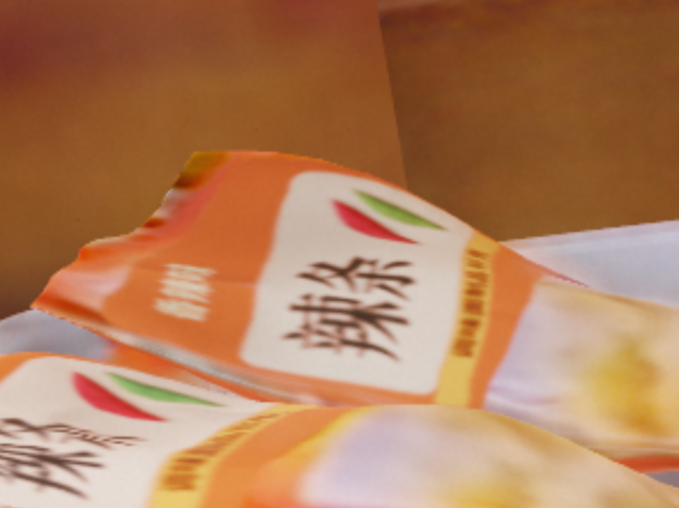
Camera distance of the orange snack bag at (298, 270), in metres? 0.478 m
the depth at the surface at (622, 394), in metres? 0.430 m
how far between the surface at (35, 401) and the surface at (123, 440)
In metres, please. 0.023 m
Compute the depth of the surface at (560, 366) in camera coordinates. In metres, please. 0.440 m
What's the z-distance of the surface at (35, 401) from the camera, in metres? 0.398 m
Is it the surface at (123, 440) or the surface at (664, 329) that's closer to the camera? the surface at (123, 440)
distance from camera to the surface at (37, 394), in metres? 0.402 m
